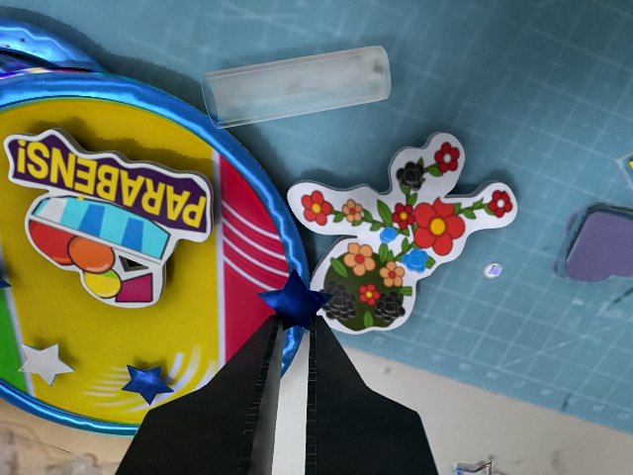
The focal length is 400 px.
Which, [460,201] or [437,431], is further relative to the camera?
[437,431]

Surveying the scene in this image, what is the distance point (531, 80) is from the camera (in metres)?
0.100

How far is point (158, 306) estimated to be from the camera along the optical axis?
11.5cm

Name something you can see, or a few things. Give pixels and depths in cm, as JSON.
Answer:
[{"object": "white star", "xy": [42, 359], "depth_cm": 11.9}, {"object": "blue star", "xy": [297, 298], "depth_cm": 7.8}, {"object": "clear plastic cap", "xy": [331, 70], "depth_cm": 8.9}, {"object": "colourful ice cream bowl cutout", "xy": [96, 192], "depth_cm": 9.7}]

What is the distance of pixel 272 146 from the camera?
0.106 metres

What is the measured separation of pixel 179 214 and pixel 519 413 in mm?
130

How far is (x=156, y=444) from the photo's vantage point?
42 millimetres

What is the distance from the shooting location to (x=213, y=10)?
0.095 metres

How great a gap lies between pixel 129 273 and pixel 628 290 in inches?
5.65

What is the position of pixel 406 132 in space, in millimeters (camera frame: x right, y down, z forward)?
(24, -27, 104)

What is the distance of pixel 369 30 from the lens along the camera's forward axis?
0.315 ft

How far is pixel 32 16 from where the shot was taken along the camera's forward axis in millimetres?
95

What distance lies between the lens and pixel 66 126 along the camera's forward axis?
0.097 metres

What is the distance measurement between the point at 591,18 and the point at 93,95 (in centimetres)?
11.9

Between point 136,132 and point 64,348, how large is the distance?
72mm

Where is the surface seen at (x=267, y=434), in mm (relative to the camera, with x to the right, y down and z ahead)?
(-7, 27, 55)

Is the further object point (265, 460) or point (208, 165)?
point (208, 165)

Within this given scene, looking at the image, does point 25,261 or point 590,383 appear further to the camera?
point 590,383
